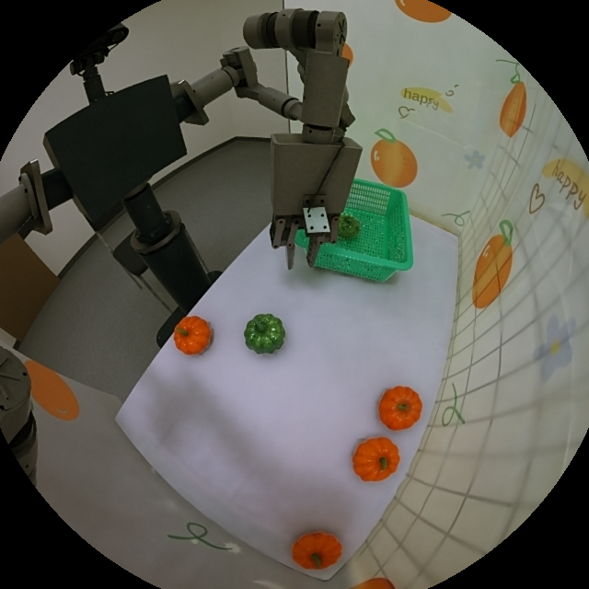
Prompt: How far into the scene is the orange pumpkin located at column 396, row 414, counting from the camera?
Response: Around 12.2 inches

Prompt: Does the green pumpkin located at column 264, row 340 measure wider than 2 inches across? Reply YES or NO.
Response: YES

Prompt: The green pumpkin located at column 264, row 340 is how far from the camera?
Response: Around 15.7 inches

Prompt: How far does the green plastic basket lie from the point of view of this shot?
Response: Around 22.9 inches

